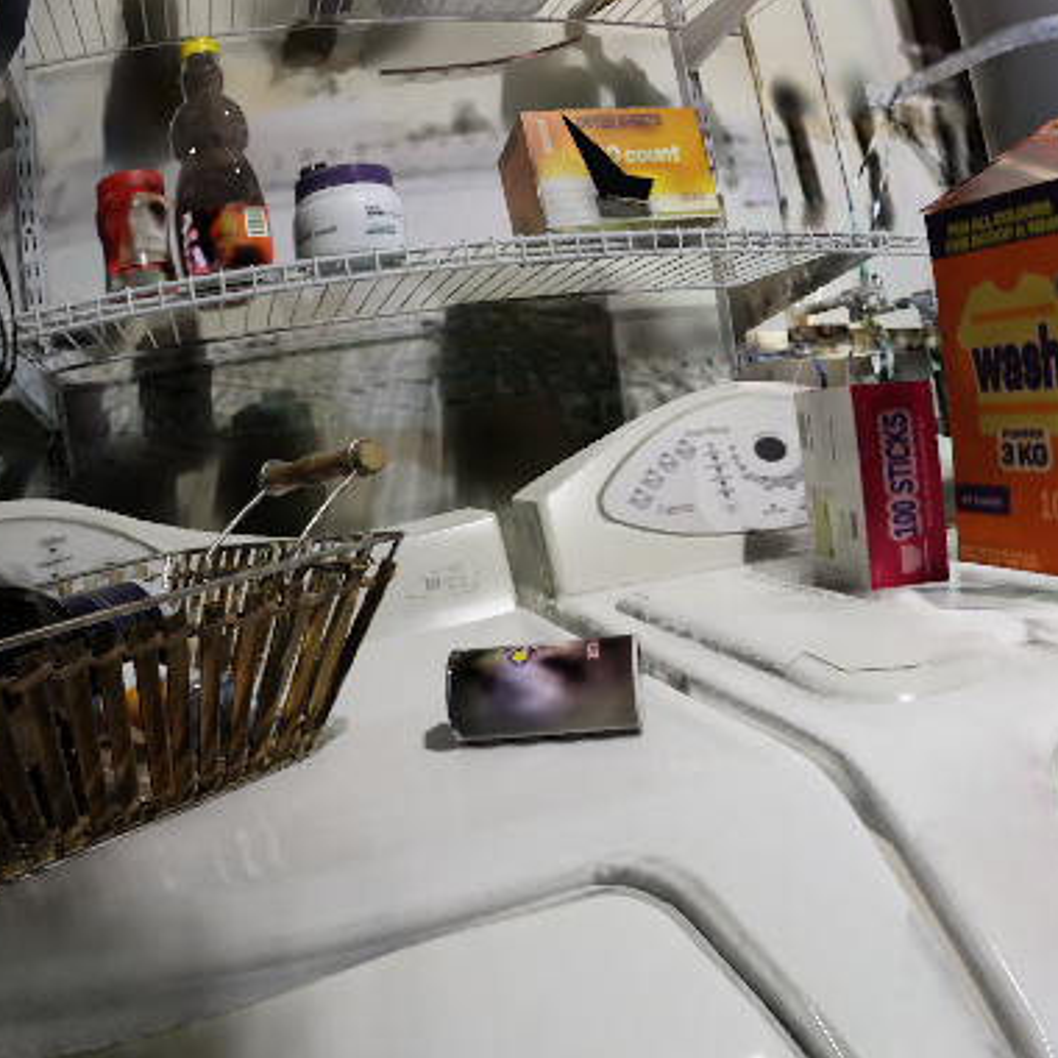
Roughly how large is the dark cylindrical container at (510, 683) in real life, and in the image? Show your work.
True size ≈ 8.9 cm
Edges: (445, 697), (642, 679)
Size in the image = √((642 - 445)² + (697 - 679)²) = 198 px
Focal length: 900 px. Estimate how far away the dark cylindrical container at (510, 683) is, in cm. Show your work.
Distance = focal length × true size / size in the image = 900 × 8.9 / 198 = 40.5 cm
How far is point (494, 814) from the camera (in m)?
0.333
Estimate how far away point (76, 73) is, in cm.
85.1
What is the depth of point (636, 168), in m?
0.774
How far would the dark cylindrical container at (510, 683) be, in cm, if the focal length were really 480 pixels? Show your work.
Distance = focal length × true size / size in the image = 480 × 8.9 / 198 = 21.6 cm
